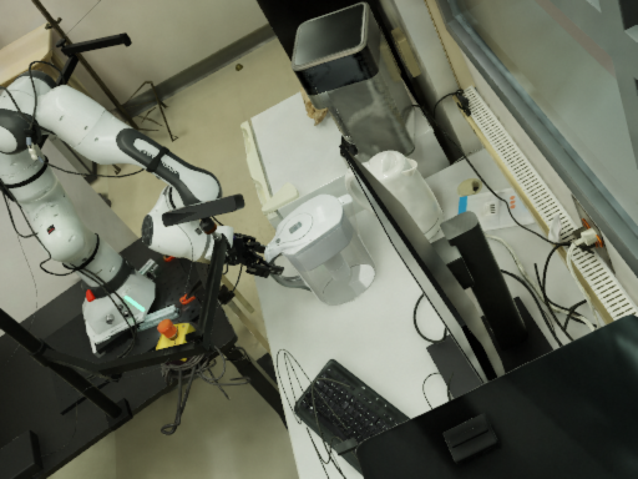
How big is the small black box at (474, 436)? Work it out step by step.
Actual size ≈ 6.4 cm
Edges: (449, 449), (492, 428)
Apparent size = √((492 - 449)² + (449 - 428)²) = 48 px
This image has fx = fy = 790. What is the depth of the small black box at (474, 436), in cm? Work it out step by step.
Depth = focal length × actual size / apparent size = 790 × 6.4 / 48 = 105.3 cm
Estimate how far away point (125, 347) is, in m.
2.11
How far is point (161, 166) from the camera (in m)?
1.69
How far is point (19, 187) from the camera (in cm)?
180.6
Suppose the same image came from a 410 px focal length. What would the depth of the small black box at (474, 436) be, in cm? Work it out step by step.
Depth = focal length × actual size / apparent size = 410 × 6.4 / 48 = 54.7 cm
